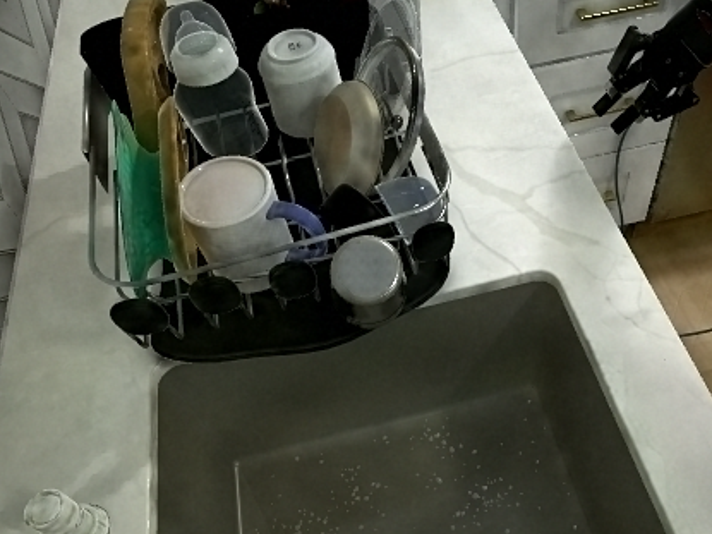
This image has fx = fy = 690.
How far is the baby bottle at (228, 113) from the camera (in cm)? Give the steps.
Physical span ≈ 7.1 cm
Edges: (188, 127), (255, 104)
Span in pixels = √((255 − 188)² + (127 − 104)²) = 71 px
Distance from the camera = focal length × physical span / span in pixels = 690 × 7.1 / 71 = 69.0 cm
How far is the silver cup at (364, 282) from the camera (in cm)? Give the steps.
Physical span ≈ 6.2 cm
Edges: (329, 282), (406, 282)
Span in pixels = 406 − 329 = 77 px
Distance from the camera = focal length × physical span / span in pixels = 690 × 6.2 / 77 = 55.6 cm
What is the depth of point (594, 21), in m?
1.28
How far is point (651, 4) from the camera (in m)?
1.25
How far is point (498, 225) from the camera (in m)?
0.74
